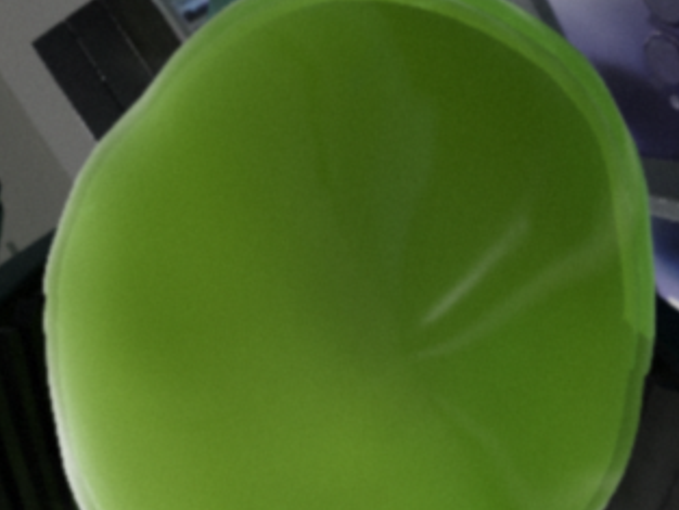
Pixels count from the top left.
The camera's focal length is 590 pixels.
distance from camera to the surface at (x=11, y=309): 4.5 centimetres
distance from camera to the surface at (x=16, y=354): 4.2 centimetres
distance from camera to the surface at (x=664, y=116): 16.4 centimetres
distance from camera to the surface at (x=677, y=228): 18.9 centimetres
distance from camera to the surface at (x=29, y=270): 5.3 centimetres
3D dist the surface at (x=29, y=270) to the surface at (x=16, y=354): 1.4 centimetres
